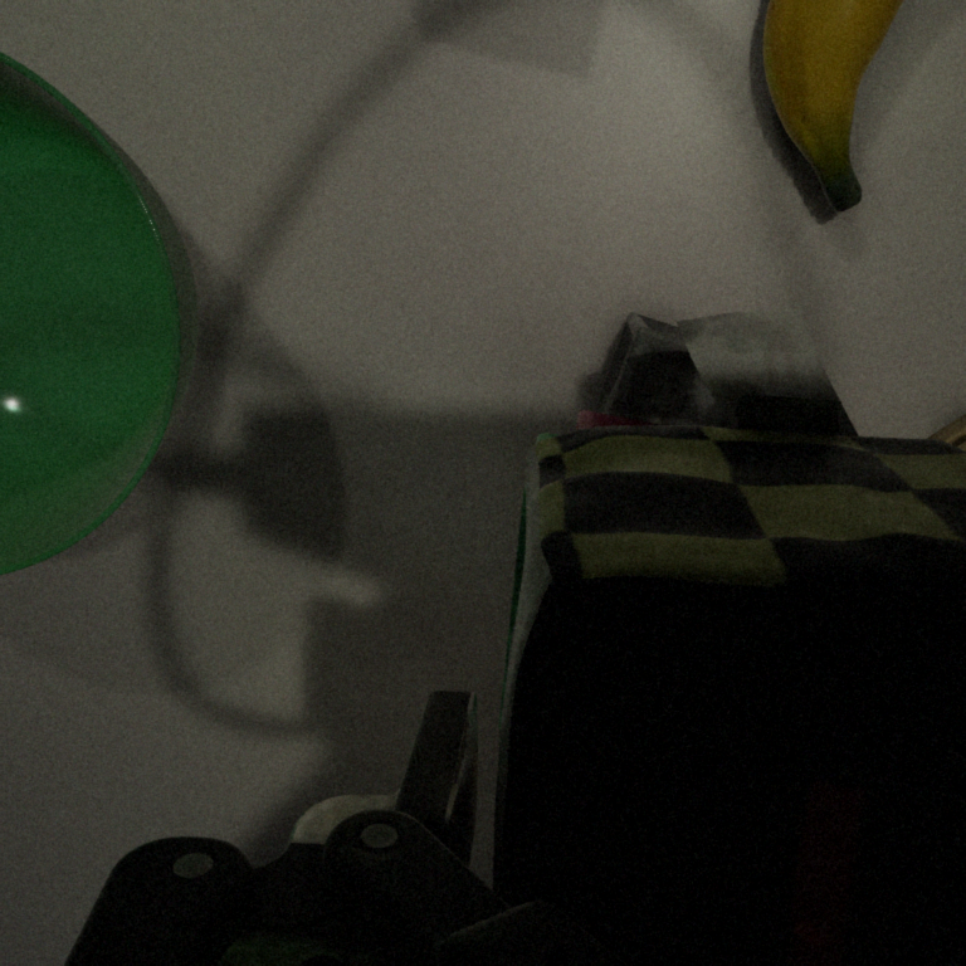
Which way should the end effector shift to line up with the yellow banana at pixel <805, 38>, left or right?
Answer: right
Which way should the end effector shift to line up with the surface at <481, 774>, left or right?
Answer: left
Which way should the end effector shift to line up with the surface at <351, 559>, left or right?
Answer: left
